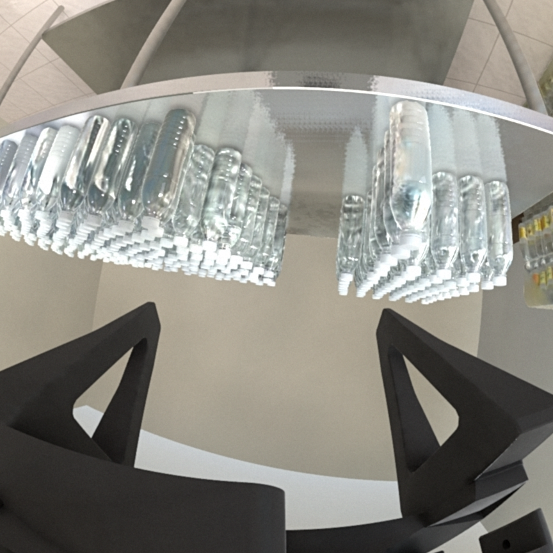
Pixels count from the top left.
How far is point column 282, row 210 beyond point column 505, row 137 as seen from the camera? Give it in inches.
19.6 in.
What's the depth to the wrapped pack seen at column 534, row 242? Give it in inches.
40.3 in.
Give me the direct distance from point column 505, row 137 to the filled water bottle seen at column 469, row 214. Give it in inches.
6.7 in.
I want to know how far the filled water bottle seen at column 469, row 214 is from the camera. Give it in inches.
19.5 in.
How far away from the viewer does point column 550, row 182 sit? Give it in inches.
16.8 in.
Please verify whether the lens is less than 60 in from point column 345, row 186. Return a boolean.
True
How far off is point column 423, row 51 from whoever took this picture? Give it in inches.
32.8 in.
